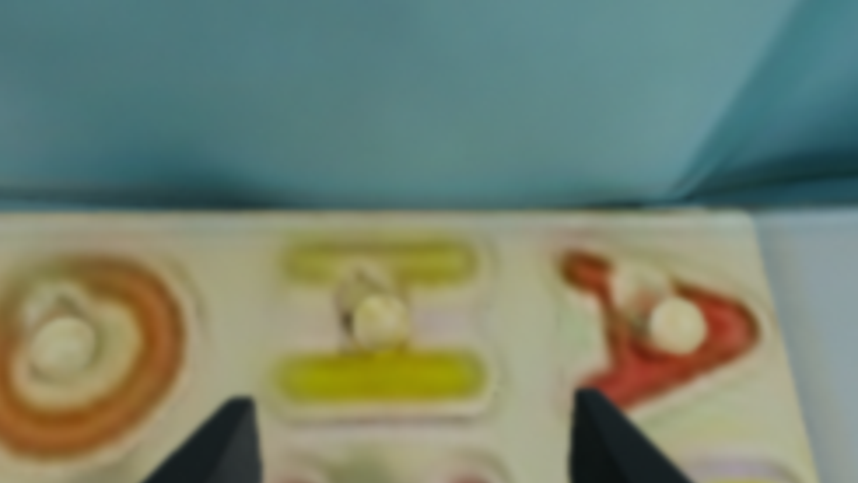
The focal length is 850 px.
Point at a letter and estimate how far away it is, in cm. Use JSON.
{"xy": [642, 323], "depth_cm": 16.4}
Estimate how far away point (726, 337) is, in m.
0.16
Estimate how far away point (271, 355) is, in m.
0.16
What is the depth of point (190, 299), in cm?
16.0
